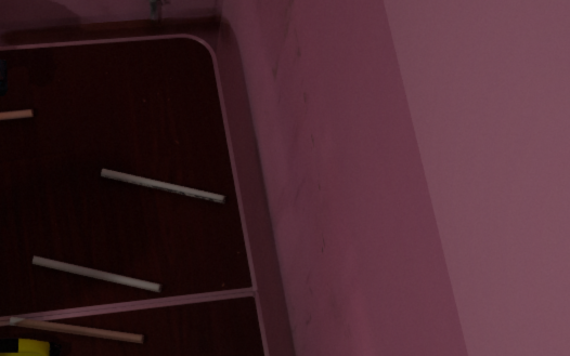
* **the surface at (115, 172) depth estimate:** 231 cm.
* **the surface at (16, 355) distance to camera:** 213 cm.
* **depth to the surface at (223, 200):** 231 cm.
